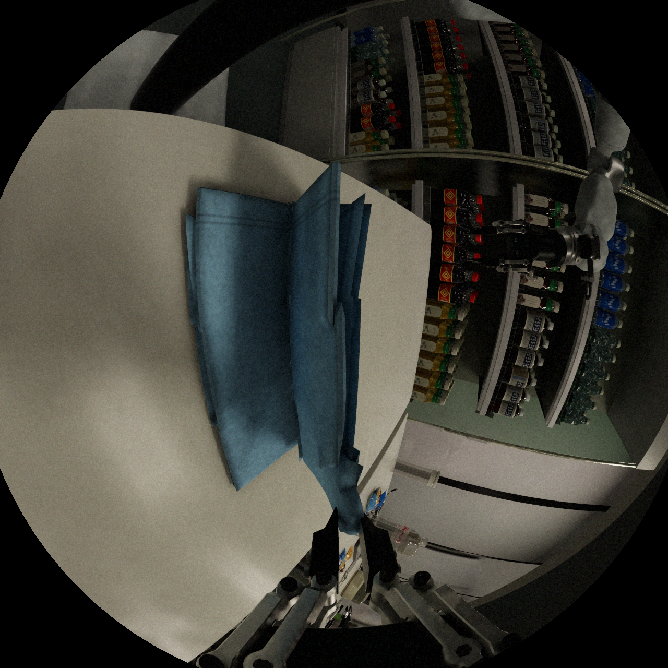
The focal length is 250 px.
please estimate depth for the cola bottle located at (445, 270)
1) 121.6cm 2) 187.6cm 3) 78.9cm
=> 3
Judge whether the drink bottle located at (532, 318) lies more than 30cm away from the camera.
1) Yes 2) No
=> 1
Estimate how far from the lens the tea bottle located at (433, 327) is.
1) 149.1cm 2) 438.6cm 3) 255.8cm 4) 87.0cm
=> 4
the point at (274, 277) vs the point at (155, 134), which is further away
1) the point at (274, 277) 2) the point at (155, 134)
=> 1
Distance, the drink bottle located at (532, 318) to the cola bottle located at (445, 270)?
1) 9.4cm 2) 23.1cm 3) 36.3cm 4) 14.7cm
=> 3
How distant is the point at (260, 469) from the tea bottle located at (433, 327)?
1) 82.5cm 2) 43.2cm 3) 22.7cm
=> 1
